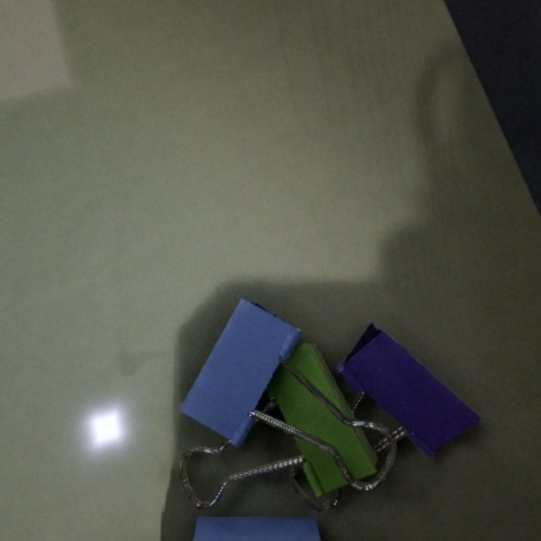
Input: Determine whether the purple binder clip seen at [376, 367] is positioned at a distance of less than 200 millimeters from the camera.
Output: yes
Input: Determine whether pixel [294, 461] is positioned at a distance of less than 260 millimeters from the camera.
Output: yes
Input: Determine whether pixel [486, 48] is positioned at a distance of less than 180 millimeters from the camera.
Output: no
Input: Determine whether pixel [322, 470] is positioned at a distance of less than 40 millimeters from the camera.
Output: no
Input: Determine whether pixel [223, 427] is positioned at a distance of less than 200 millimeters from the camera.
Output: yes
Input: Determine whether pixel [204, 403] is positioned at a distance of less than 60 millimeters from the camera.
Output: no
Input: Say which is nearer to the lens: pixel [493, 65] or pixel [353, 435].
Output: Should be pixel [353, 435].
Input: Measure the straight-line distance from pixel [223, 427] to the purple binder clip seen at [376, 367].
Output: I get 42 millimeters.
